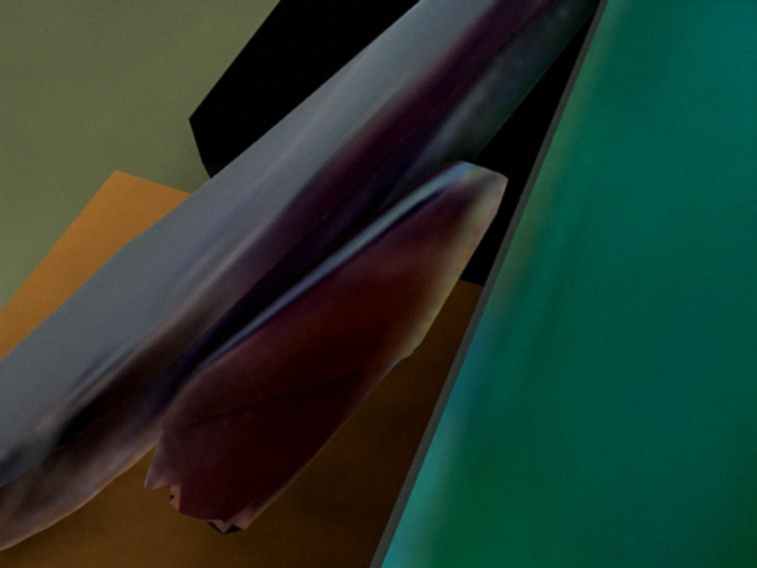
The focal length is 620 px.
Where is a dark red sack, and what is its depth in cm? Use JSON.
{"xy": [289, 344], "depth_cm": 20.8}
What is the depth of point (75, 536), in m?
0.36
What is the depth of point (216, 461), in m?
0.23
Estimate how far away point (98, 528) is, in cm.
35.8
